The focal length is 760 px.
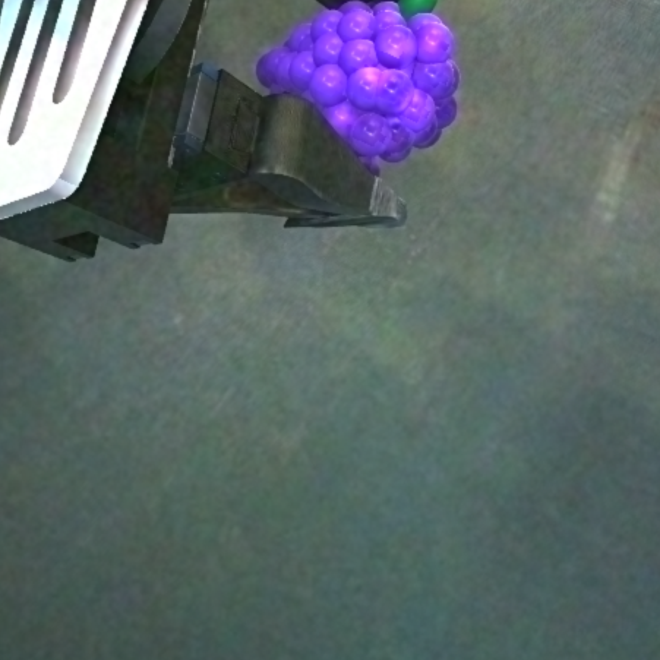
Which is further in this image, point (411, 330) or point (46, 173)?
point (411, 330)

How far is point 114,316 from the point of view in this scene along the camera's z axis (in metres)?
0.394

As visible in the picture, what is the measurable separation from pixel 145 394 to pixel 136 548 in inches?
2.84

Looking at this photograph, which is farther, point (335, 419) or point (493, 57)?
point (493, 57)

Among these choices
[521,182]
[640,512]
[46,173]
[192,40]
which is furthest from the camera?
[521,182]

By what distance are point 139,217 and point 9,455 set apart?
28.2cm

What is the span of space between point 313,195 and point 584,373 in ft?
0.775

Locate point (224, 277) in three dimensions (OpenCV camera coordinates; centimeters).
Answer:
(-5.4, -2.7, 39.3)

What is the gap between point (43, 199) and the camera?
5.14 inches

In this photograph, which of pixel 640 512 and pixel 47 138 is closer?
pixel 47 138

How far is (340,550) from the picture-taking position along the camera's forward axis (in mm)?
356

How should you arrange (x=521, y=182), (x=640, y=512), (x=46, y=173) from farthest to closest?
(x=521, y=182) > (x=640, y=512) > (x=46, y=173)

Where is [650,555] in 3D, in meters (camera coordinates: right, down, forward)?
(0.140, 0.098, 0.343)

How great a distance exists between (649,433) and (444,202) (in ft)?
0.484

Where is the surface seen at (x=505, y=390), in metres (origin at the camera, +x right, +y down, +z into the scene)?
(0.083, 0.028, 0.366)

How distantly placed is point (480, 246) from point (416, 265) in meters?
0.034

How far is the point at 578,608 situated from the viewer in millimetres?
341

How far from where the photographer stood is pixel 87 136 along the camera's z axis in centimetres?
12.5

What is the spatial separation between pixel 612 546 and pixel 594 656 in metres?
0.046

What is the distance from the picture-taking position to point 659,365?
362 mm

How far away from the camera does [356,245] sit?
0.391m

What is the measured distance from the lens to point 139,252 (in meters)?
0.401

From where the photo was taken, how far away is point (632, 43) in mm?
403
